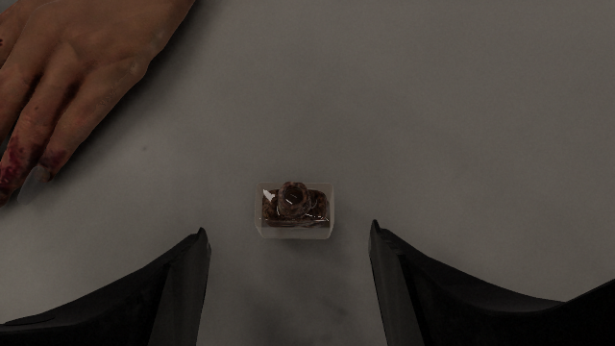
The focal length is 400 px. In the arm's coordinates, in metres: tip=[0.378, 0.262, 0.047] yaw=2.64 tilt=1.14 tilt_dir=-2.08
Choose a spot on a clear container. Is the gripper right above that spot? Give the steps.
Clear container: pixel (306, 203)
Going straight down, the gripper lands at: (293, 248)
Offset right in the picture ≈ 0.006 m
Offset up in the picture ≈ 0.011 m
Picture right, in the arm's axes = (cos(yaw), sin(yaw)) = (cos(2.64), sin(2.64)) = (-0.877, 0.481)
Picture up, in the arm's axes = (-sin(yaw), cos(yaw)) = (-0.481, -0.877)
Move = offset right × picture right + offset up × picture up = 0.006 × (-0.877, 0.481) + 0.011 × (-0.481, -0.877) = (-0.011, -0.007) m
Goal = tip + move = (0.378, 0.262) + (-0.011, -0.007) = (0.367, 0.255) m
Distance to move = √((-0.011)² + (-0.007)²) = 0.013 m
Lined up (within 0.02 m)? 0.013 < 0.02, so yes
